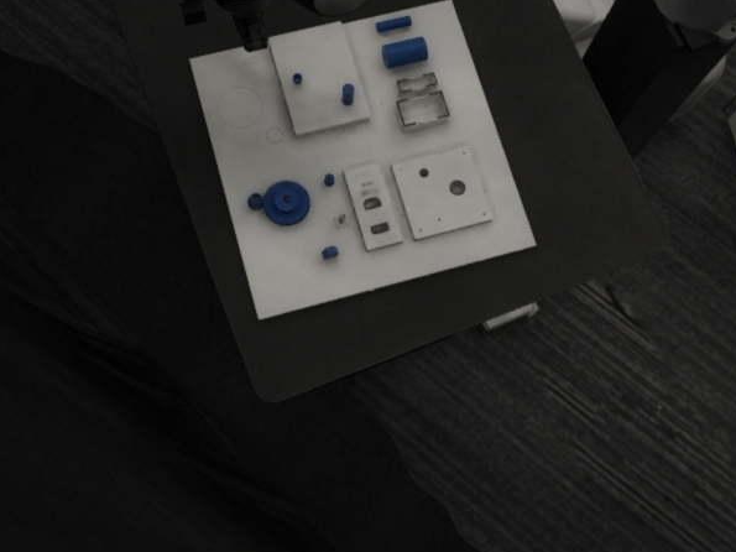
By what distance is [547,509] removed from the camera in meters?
1.91

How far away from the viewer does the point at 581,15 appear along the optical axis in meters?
1.84

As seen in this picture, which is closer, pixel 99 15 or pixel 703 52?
pixel 703 52

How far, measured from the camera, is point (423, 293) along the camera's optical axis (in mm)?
1238

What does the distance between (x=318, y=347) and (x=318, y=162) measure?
0.25 meters

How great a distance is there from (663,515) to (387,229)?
1.05 meters

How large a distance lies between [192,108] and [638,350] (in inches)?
45.60

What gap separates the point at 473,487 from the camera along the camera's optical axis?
1.91 m

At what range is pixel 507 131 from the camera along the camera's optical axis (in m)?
1.30

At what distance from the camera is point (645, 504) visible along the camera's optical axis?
1921 millimetres

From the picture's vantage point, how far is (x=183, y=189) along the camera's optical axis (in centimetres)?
125.6

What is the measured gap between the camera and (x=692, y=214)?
2.09 metres

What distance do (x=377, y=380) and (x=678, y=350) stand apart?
0.65 meters

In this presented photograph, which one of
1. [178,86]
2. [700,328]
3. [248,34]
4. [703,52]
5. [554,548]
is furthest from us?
[700,328]

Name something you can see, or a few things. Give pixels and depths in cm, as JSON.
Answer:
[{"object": "large blue cylinder", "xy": [396, 51], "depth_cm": 128.4}, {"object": "white task board", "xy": [423, 191], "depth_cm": 125.8}]

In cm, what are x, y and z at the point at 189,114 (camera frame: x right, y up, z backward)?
(-24.4, 22.1, -128.5)

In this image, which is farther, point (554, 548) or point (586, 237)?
point (554, 548)

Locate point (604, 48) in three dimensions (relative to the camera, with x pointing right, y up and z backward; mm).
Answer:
(396, 381, -1567)
